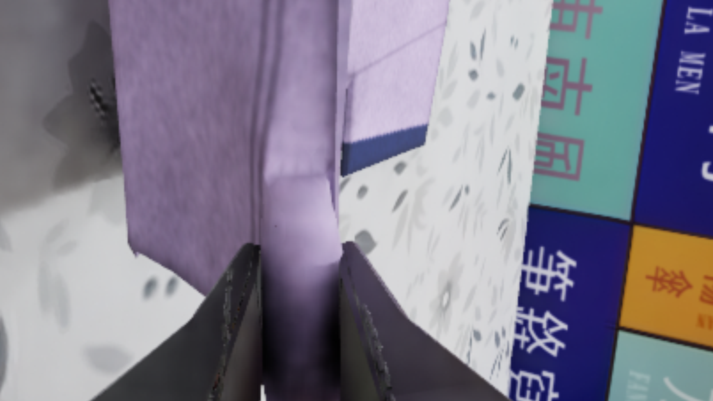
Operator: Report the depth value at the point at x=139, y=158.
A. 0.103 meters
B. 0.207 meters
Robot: B. 0.207 meters
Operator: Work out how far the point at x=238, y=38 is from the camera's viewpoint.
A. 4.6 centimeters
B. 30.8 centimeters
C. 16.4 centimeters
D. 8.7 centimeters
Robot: C. 16.4 centimeters
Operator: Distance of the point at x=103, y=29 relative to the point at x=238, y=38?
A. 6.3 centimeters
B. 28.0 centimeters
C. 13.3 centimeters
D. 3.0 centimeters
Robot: C. 13.3 centimeters
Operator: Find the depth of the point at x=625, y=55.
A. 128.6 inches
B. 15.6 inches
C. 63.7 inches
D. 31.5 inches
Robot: D. 31.5 inches
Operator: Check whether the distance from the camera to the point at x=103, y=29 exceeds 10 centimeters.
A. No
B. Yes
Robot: B. Yes
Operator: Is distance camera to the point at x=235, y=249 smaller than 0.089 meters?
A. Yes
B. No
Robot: B. No
